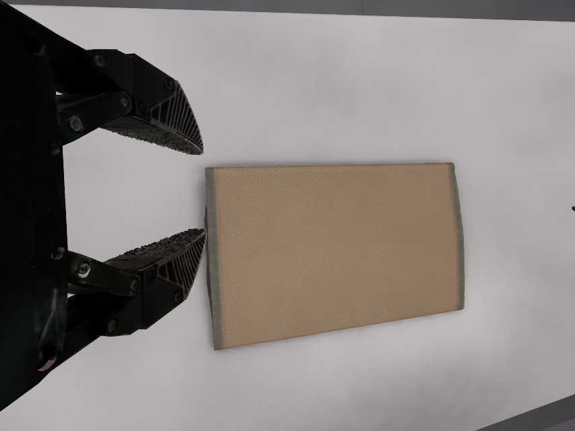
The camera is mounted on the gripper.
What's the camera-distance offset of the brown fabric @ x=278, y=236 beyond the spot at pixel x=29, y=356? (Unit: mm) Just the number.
284
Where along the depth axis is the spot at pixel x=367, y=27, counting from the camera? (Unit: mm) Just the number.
411
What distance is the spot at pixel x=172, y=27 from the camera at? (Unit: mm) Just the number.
362
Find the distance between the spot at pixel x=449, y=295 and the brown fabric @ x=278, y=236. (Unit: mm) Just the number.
251
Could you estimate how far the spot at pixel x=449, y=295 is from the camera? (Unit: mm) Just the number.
401
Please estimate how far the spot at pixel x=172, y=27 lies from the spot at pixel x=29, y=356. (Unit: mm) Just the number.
404
